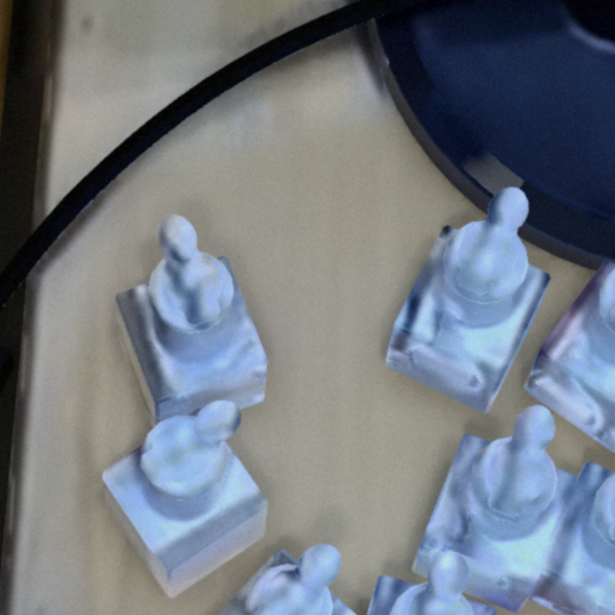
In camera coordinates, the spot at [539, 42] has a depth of 0.649 meters.
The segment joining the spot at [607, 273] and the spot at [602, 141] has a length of 0.034 meters.
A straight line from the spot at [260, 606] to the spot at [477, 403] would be 0.095 meters long.
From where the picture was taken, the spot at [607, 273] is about 0.624 meters away.
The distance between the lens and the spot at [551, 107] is 0.646 meters.
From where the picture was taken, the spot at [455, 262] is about 0.593 meters away.
